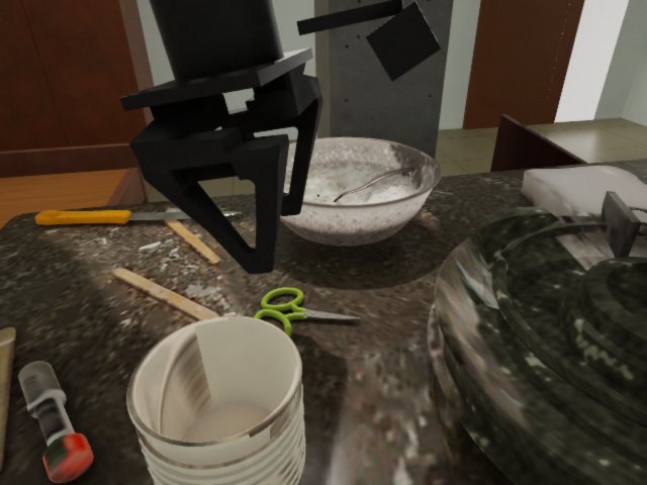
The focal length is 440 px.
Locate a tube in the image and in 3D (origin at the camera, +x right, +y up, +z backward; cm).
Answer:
(47,399), at (-15.4, -8.7, -24.3)

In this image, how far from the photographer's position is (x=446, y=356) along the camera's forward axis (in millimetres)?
239

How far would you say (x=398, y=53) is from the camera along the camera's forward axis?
189 mm

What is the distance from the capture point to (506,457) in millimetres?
195

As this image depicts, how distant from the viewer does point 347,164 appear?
50.5 cm

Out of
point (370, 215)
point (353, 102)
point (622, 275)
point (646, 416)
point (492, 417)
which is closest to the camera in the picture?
point (646, 416)

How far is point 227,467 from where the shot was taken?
136mm

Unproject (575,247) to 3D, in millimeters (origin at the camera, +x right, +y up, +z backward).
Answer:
(181, -3, -314)

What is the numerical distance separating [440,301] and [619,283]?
0.101 metres

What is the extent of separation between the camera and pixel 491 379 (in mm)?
202

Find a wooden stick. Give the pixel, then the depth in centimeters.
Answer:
(182, 302), 33.8 centimeters

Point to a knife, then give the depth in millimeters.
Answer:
(52, 215), 463 millimeters

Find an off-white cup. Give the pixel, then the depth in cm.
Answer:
(196, 471), 13.5 cm

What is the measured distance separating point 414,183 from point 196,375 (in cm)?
33.3

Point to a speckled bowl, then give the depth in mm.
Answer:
(357, 150), 504 mm

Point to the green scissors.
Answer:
[295,315]

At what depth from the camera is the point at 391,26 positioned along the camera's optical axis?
0.185 m

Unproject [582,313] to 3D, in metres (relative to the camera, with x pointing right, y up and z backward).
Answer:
(0.139, -0.038, -0.233)

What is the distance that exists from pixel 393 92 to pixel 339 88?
0.287ft

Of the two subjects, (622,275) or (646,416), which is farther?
(622,275)

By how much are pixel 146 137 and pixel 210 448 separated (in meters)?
0.132

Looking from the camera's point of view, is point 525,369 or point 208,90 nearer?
point 208,90

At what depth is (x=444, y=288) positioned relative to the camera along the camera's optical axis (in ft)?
0.851
